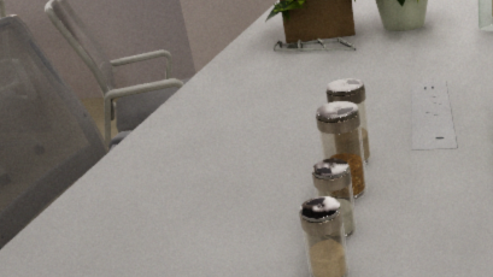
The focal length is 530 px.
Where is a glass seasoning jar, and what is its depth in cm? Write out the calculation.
Pixel: (320, 253)
Edges: (307, 259), (346, 253)
Apparent size = √((346 - 307)² + (259 - 253)²) = 39 px
Physical size ≈ 4.2 cm
Distance from the camera = focal length · physical size / apparent size = 530 · 4.2 / 39 = 57.1 cm
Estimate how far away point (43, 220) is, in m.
0.773
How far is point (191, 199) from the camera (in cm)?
76.9
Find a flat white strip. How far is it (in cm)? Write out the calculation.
Pixel: (428, 123)
Edges: (411, 115), (452, 115)
Apparent size = 452 - 411 = 41 px
Physical size ≈ 6.9 cm
Distance from the camera = focal length · physical size / apparent size = 530 · 6.9 / 41 = 89.2 cm
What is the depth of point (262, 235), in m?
0.658
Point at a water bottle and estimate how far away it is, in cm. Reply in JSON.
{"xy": [487, 17], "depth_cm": 132.9}
